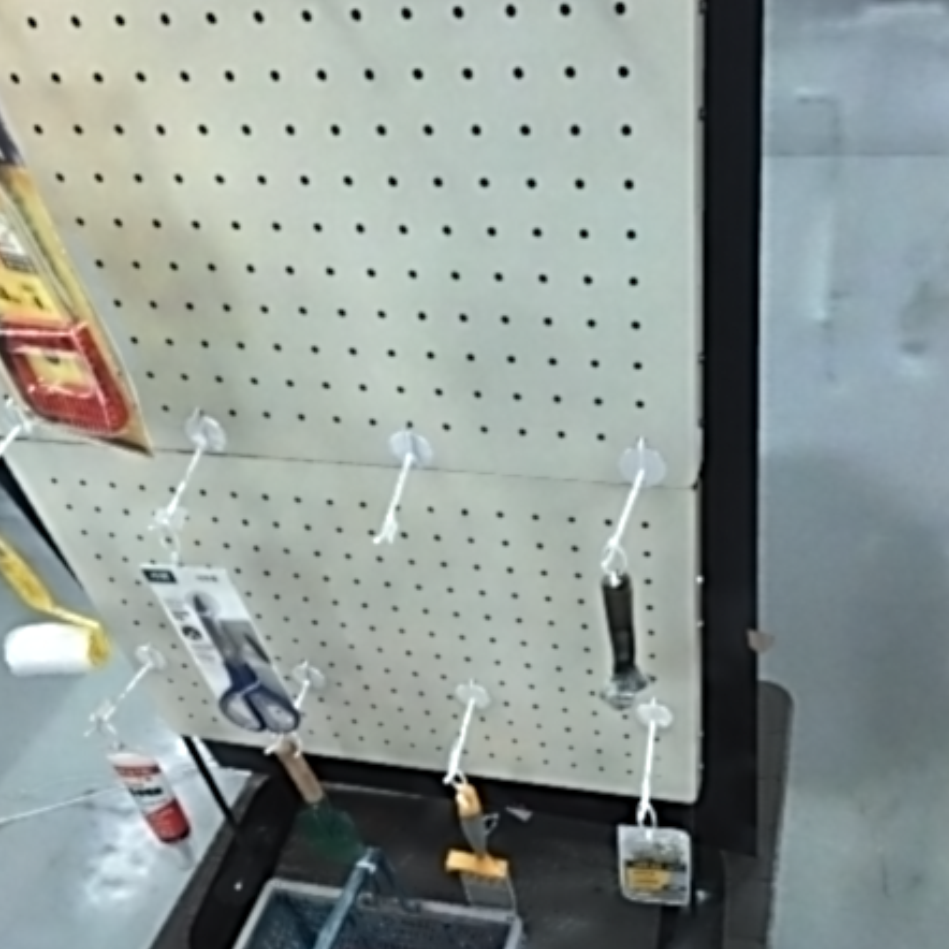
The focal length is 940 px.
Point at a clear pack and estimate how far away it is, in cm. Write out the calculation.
Position in the image: (655, 851)
Opposite edges: (620, 852), (688, 852)
Size in pixels = 688 - 620 = 68 px
Actual size ~ 6.4 cm
Depth = focal length * actual size / size in pixels = 940 * 6.4 / 68 = 88.5 cm
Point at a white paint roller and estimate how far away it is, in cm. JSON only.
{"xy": [41, 651], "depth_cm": 82.9}
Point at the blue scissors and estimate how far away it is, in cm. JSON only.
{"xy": [226, 628], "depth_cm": 77.2}
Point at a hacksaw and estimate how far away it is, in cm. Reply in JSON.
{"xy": [20, 331], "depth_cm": 59.6}
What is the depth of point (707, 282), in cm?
60.7
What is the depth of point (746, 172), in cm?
55.3
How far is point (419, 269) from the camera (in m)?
0.605
